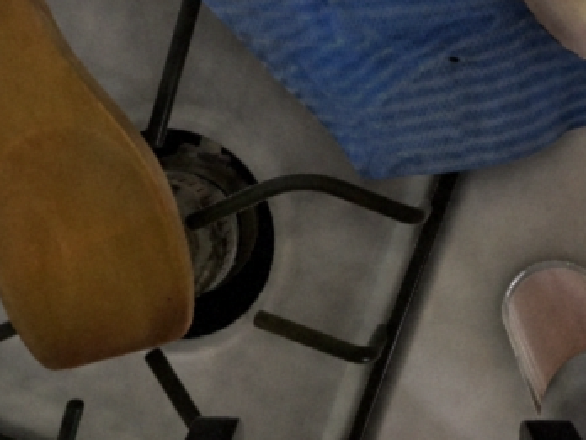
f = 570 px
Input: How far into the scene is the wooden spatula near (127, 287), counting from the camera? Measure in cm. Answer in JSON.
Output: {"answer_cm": 22.0}
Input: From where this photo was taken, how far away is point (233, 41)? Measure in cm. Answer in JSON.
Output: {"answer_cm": 25.4}
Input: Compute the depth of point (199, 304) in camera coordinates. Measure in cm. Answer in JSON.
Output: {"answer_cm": 34.7}
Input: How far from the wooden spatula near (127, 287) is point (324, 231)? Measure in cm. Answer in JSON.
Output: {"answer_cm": 8.8}
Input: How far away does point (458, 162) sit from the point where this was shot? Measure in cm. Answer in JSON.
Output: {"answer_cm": 19.8}
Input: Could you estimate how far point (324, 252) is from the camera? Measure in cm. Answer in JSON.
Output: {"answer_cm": 26.6}
